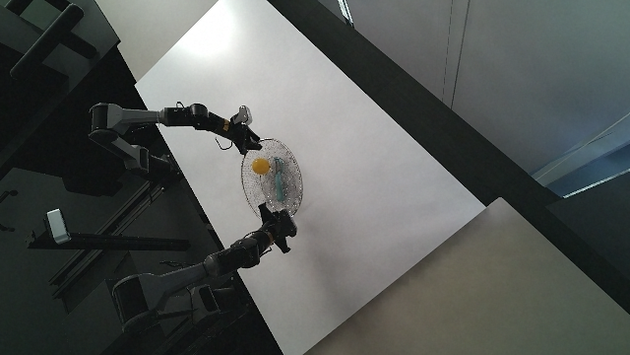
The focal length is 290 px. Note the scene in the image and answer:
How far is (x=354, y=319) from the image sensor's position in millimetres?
872

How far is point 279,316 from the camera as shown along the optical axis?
3.090 ft

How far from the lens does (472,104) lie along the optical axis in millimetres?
1407

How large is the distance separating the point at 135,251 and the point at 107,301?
19.5cm

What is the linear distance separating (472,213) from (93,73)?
1.989 metres

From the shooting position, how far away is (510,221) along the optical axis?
0.799 metres

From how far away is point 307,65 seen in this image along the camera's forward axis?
3.733 ft

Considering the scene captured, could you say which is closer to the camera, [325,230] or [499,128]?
[325,230]

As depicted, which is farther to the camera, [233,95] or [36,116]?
[36,116]

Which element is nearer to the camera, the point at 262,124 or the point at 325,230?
the point at 325,230

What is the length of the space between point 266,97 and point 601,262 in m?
1.600

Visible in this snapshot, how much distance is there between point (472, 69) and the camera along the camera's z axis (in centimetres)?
120.2

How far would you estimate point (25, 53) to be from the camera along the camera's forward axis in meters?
1.499

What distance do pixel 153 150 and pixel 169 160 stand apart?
1.342 metres

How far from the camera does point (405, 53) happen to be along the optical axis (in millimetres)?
1627

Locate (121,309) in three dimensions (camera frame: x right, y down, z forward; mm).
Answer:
(-383, 260, 584)

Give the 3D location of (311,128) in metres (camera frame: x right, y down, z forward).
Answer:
(-0.012, -0.176, 1.065)
